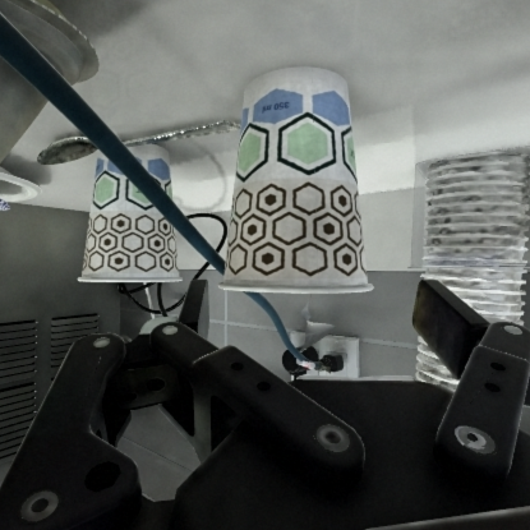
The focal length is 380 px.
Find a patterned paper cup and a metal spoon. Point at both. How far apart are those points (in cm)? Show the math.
Patterned paper cup: at (280, 247), depth ~ 18.7 cm
Metal spoon: at (65, 147), depth ~ 31.5 cm
Gap in the image plane ~ 18.4 cm
Depth gap = 31.5 - 18.7 = 12.8 cm
Straight-line distance = sqrt(gap in the image plane**2 + depth gap**2) = sqrt(18.4**2 + 12.8**2) = 22.4 cm
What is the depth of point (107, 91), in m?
0.225
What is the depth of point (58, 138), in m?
0.309
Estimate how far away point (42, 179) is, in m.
0.454
